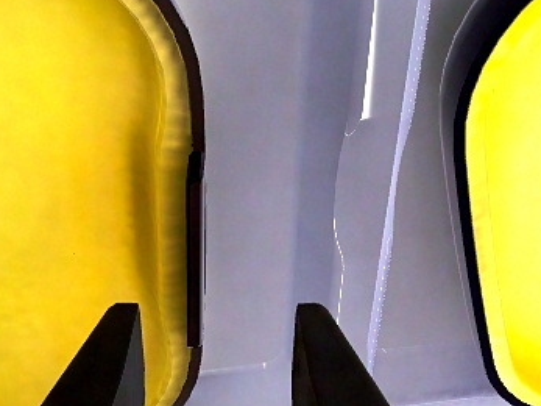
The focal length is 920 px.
Which sits in front relative to the camera, pixel (156, 35) or pixel (14, 384)? Tell me briefly.
pixel (156, 35)
From pixel (111, 316), how far is pixel (74, 63)? [millimetres] Tell me briefly.
They're about 29 millimeters apart.
distance from camera to pixel (30, 239)? [millimetres] Tell me briefly.
119 millimeters, roughly.
What's the z-distance of pixel (2, 131) from the camera? [millimetres] Tell me briefly.
Roughly 108 millimeters from the viewpoint.
How far does pixel (111, 316) lie from the point of view of this shot? [millimetres] Tell me briefly.
99 millimeters from the camera.
If I drew a straight line from pixel (102, 121) to pixel (2, 131), how long would it be? [millimetres] Tell me briefly.
Around 12 millimeters, point to point.
what is distance of pixel (102, 121) to the camera
[millimetres] Tell me briefly.
Maybe 109 millimeters.
